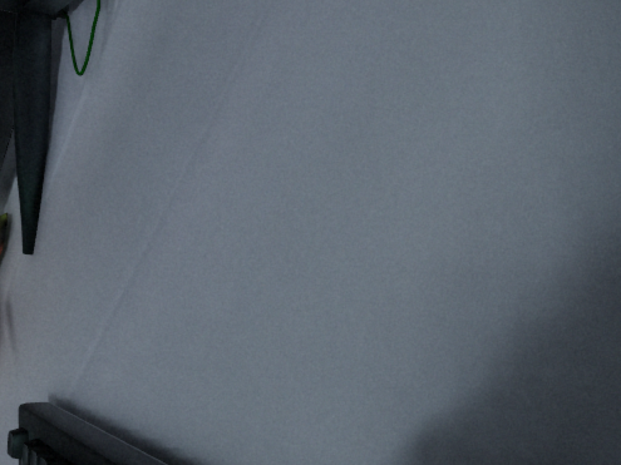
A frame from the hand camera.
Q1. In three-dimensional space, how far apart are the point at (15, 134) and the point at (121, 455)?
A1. 29.8 cm

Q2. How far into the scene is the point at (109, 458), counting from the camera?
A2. 29.3 cm

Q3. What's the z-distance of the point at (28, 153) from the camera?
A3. 50.1 cm

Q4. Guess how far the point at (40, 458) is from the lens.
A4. 34.8 cm

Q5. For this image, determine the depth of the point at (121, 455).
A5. 29.6 cm

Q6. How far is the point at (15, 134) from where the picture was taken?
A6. 49.6 cm

